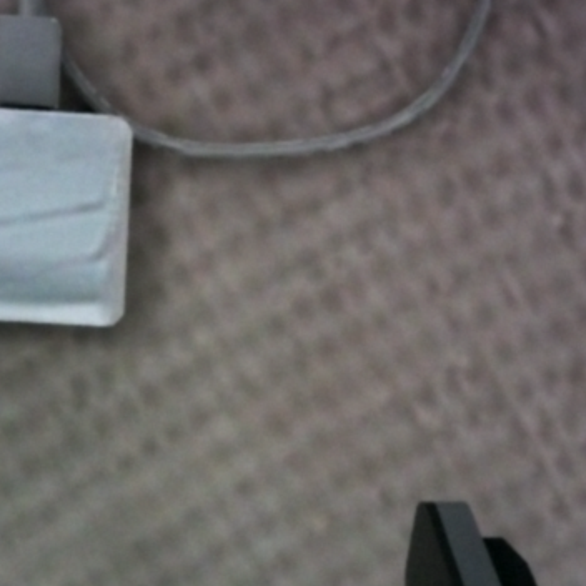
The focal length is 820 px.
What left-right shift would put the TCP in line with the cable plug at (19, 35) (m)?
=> About 0.035 m left.
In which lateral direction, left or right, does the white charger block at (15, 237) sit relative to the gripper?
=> Going by the photo, left.
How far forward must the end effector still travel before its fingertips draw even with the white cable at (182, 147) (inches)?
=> About 4.1 in.
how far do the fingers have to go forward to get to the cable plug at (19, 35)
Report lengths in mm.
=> Around 103 mm forward.
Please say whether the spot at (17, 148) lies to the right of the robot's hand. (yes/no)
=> No.
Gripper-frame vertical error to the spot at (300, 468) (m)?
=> The gripper's vertical error to the spot at (300, 468), expressed in its own frame, is 0.053 m down.
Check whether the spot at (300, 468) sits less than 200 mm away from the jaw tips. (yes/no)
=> Yes.
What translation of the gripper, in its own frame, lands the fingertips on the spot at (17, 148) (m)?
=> It's 0.034 m left, 0.035 m up and 0.082 m forward.
